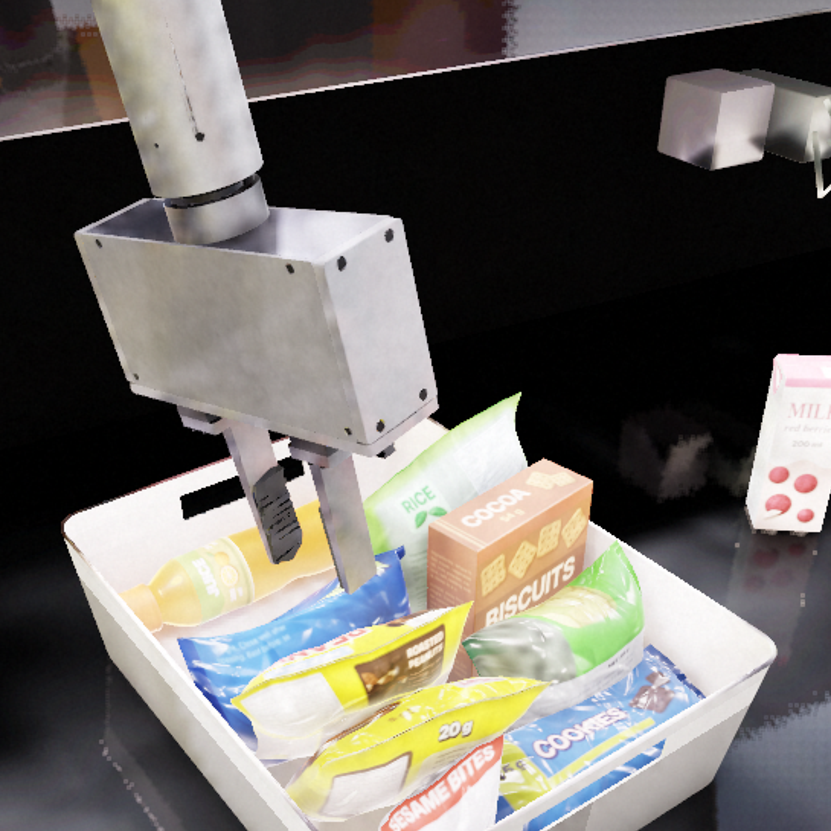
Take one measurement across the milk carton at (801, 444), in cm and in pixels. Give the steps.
Physical span ≈ 12.5 cm
Edges: (784, 530), (820, 355)
Span in pixels = sqrt((820 - 784)^2 + (530 - 355)^2) = 179 px
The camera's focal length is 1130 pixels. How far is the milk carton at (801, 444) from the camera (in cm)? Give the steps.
Depth = focal length * physical span / span in pixels = 1130 * 12.5 / 179 = 78.9 cm
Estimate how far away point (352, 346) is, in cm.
42.5
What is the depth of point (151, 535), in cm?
71.3
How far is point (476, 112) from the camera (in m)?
0.977
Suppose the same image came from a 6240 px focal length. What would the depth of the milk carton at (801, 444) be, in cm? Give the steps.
Depth = focal length * physical span / span in pixels = 6240 * 12.5 / 179 = 435.8 cm
